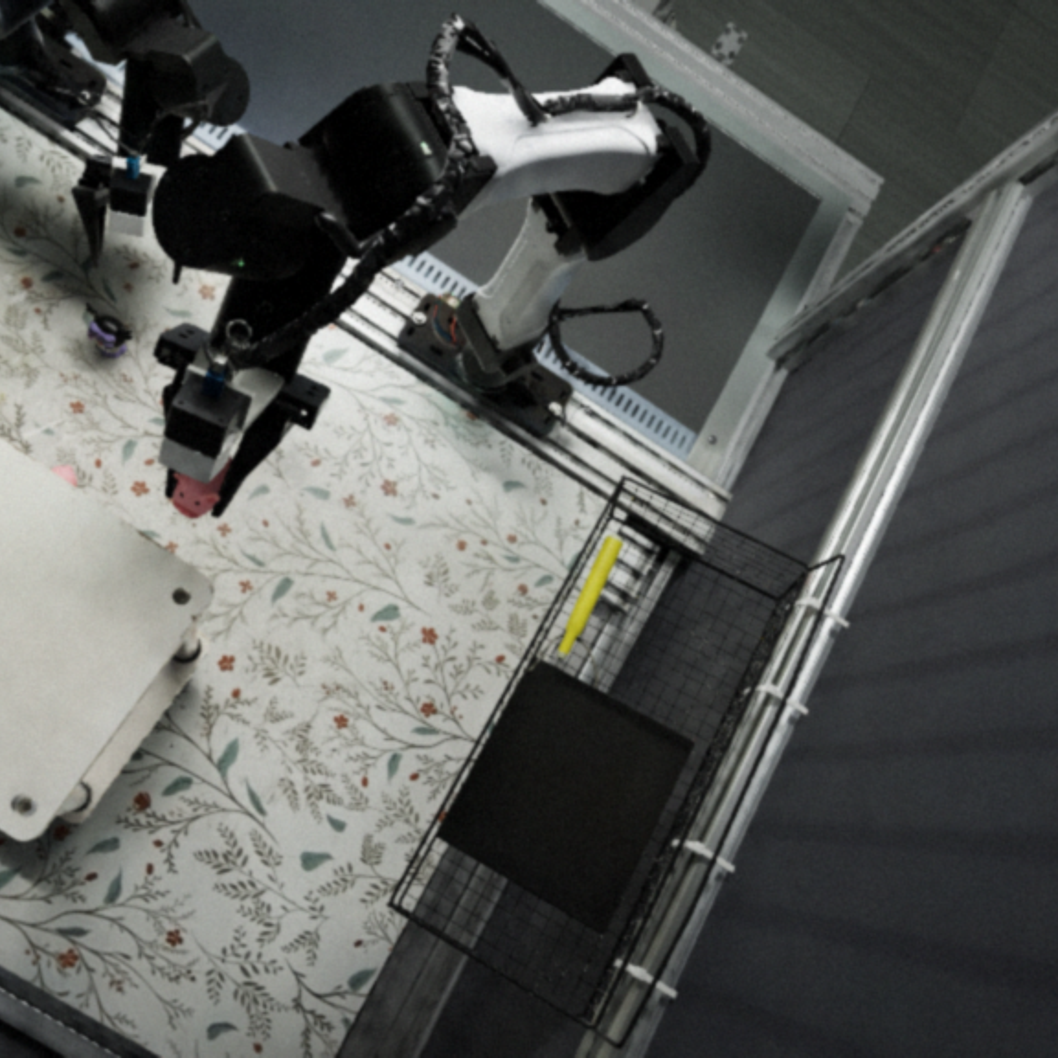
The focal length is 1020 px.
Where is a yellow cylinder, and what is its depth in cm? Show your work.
Location: (597, 581)
Edges: (559, 659), (617, 534)
Size in the image = sqrt((617 - 559)^2 + (659 - 534)^2) = 138 px
True size: about 11.3 cm
Distance from the camera = focal length * true size / size in the image = 1020 * 11.3 / 138 = 83.5 cm
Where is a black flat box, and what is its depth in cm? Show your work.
Location: (559, 842)
Edges: (519, 885), (618, 699)
Size in the image = sqrt((618 - 519)^2 + (885 - 699)^2) = 211 px
True size: about 15.7 cm
Distance from the camera = focal length * true size / size in the image = 1020 * 15.7 / 211 = 75.9 cm
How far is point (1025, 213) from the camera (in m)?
0.88
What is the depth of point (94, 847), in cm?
93.9
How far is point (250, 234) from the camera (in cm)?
51.6
